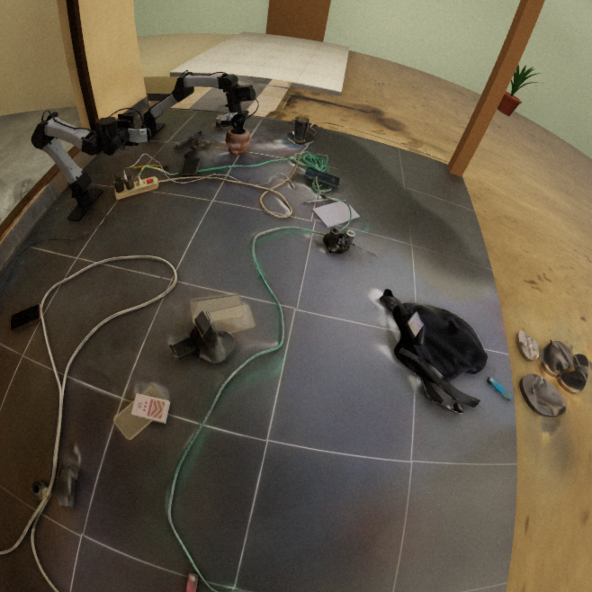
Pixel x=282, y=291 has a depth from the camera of 100.9 cm.
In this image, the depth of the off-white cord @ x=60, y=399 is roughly 69.5 cm.
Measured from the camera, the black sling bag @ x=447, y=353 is 91.0 cm away.
